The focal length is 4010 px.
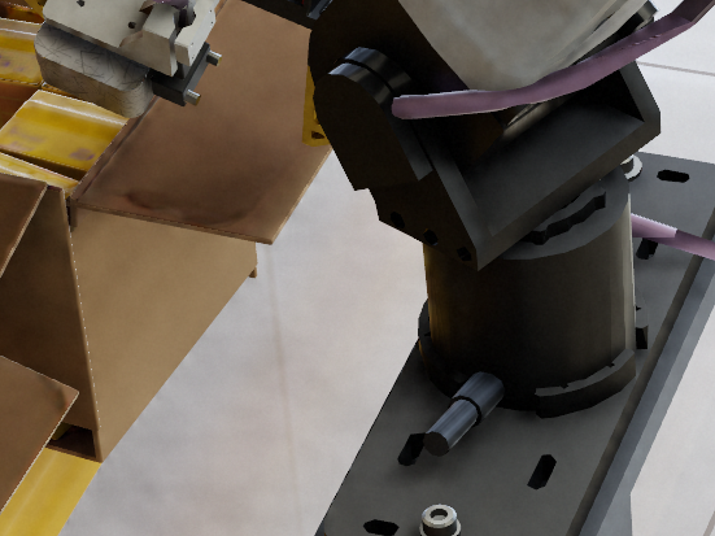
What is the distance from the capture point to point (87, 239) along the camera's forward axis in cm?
154.8

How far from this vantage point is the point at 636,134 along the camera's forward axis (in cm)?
118.5

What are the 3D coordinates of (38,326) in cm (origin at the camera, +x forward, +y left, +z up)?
(157.1, 12.5, -2.3)

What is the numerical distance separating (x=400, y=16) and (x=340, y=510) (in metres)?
0.149

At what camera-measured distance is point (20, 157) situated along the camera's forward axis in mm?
1596

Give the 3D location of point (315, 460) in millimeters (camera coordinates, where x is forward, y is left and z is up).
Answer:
(2185, 23, -104)

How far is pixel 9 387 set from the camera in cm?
143.2

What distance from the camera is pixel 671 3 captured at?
2.493 metres

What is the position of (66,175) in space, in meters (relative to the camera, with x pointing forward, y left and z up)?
(1.589, 0.115, 0.037)

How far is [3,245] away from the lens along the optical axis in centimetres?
149.9

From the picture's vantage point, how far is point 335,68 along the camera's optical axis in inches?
45.05

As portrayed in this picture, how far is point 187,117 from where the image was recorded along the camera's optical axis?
1.551 meters

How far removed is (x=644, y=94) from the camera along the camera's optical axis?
118.7 centimetres
